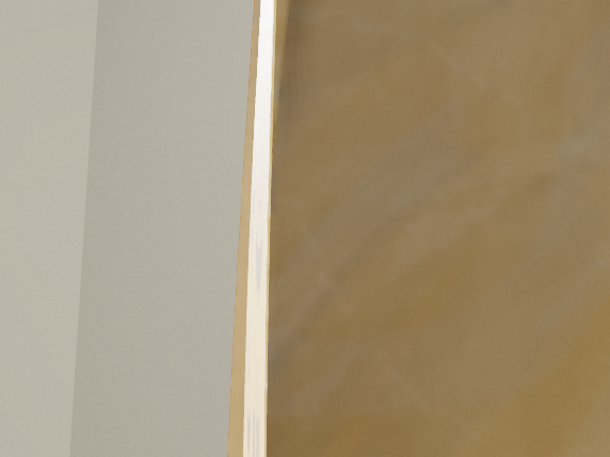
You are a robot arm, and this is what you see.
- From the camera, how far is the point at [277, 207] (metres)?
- About 0.320 m
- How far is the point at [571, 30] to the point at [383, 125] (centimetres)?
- About 5.8 cm
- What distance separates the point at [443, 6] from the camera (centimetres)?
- About 32.5 cm
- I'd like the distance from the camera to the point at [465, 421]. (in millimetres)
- About 348 mm
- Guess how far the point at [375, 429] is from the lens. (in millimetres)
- About 339 mm
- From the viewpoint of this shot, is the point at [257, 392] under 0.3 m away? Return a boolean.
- True
